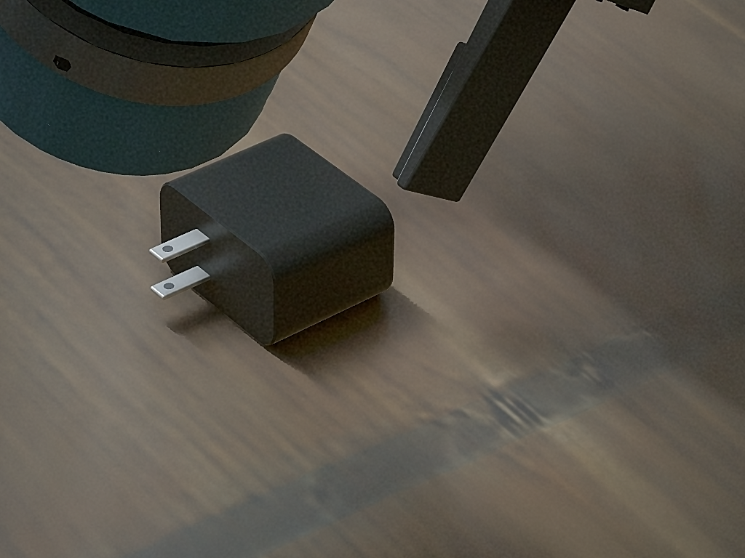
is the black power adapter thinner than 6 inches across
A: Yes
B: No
A
